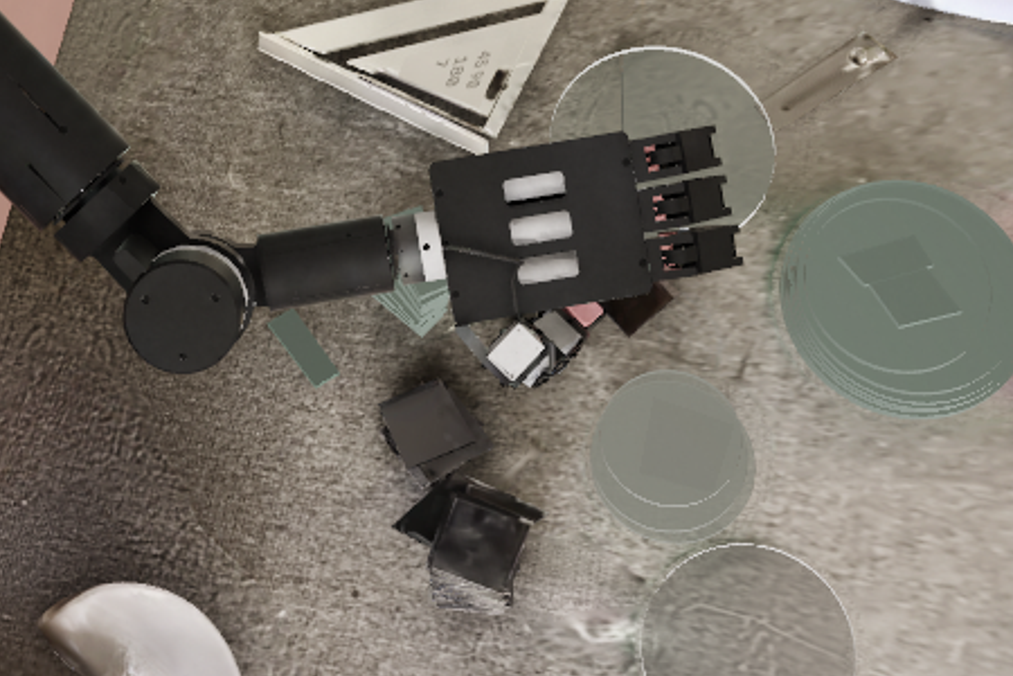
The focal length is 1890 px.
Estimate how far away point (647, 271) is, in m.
1.233
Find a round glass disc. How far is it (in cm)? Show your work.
Location: (721, 632)
Opposite edges: (642, 651), (854, 651)
Span in pixels = 854 - 642 = 212 px
Real span: about 14.5 cm
Distance from the camera = focal length * real span / span in pixels = 1890 * 14.5 / 212 = 129.3 cm
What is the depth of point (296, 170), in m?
1.391
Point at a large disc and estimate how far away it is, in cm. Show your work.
Location: (840, 312)
Opposite edges: (804, 286), (992, 286)
Span in pixels = 992 - 804 = 188 px
Real span: about 13.7 cm
Distance from the camera = focal length * real span / span in pixels = 1890 * 13.7 / 188 = 137.7 cm
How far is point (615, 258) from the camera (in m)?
1.231
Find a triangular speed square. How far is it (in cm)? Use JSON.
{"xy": [449, 68], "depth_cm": 142.3}
